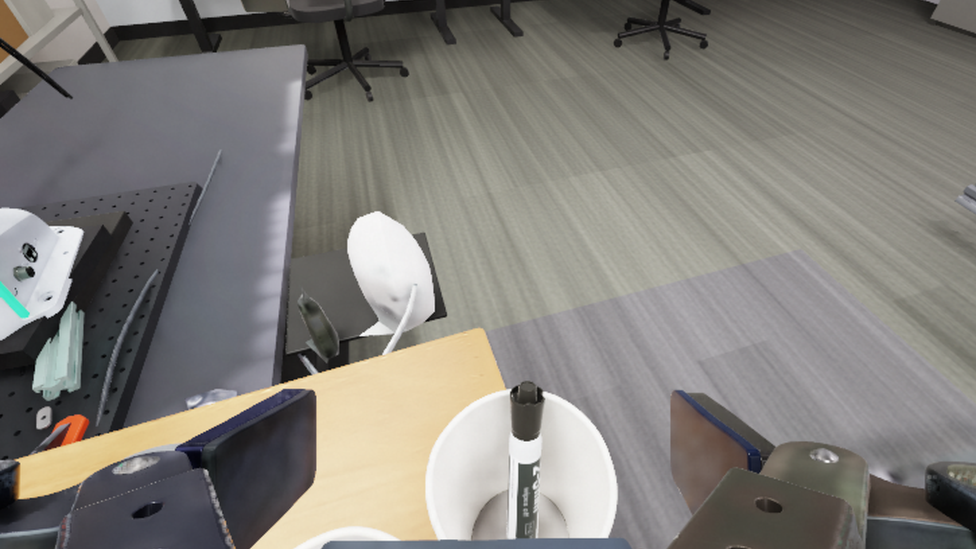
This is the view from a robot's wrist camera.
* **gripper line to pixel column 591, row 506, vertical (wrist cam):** 3.4 inches down
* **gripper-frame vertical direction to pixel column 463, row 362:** down
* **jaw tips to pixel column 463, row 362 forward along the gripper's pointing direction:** 10.6 inches
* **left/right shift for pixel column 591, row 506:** 1.7 inches right
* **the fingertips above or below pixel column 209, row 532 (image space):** above
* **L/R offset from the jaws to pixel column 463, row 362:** 1.6 inches left
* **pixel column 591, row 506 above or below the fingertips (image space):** below
